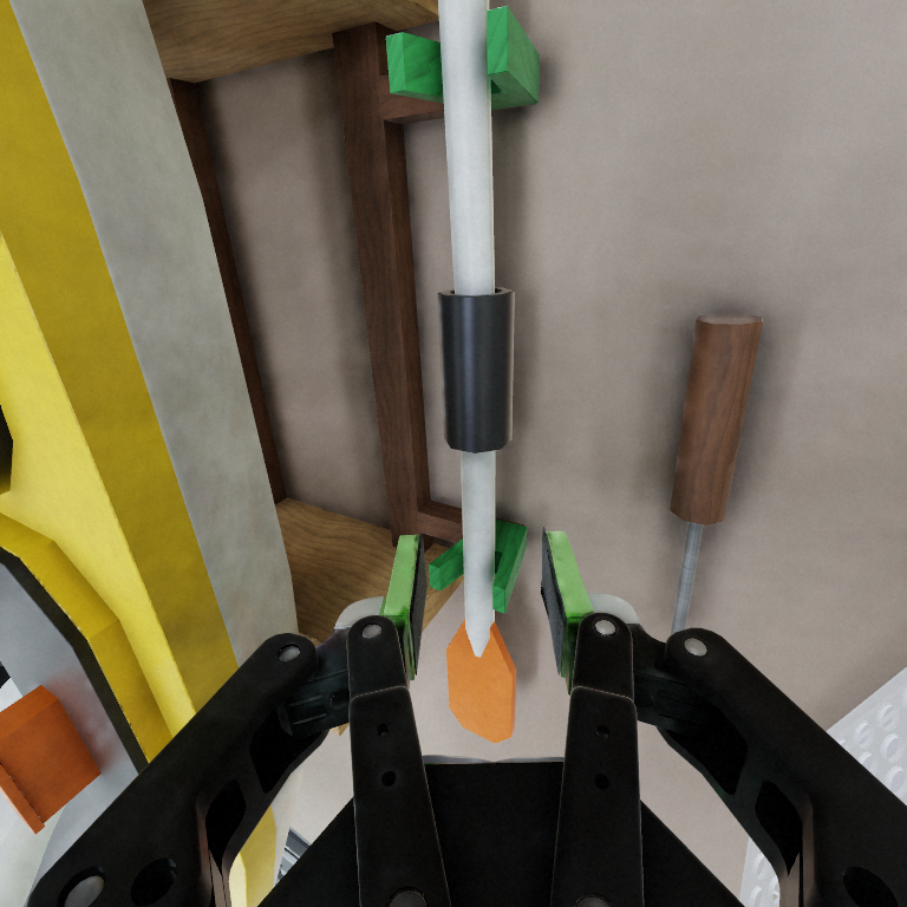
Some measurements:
Should the arm shift up or down, in the image from its camera, to be aimed at point column 441, row 314?
=> Up.
Should the arm shift up or down, in the image from its camera, to be aimed at point column 327, row 92?
=> Up.
In this image, is point column 522, row 478 less than 10 cm from the tips of the fingers? True or false?
=> True.
